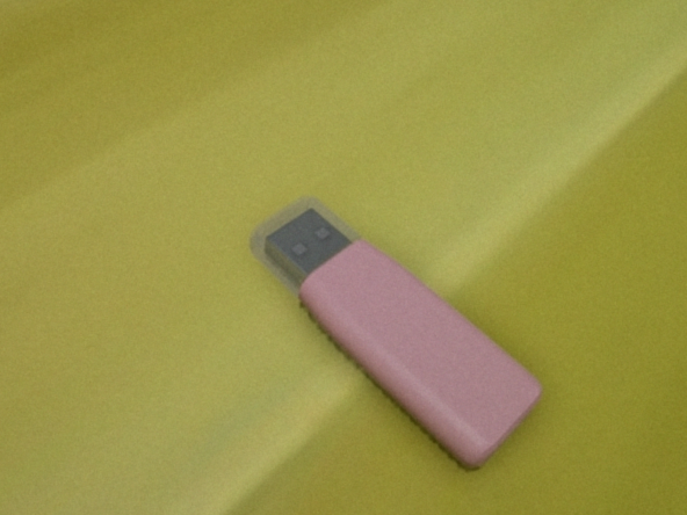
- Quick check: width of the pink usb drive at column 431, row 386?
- 1.8 cm
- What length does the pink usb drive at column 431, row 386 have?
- 3.9 cm
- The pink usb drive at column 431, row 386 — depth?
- 10.6 cm
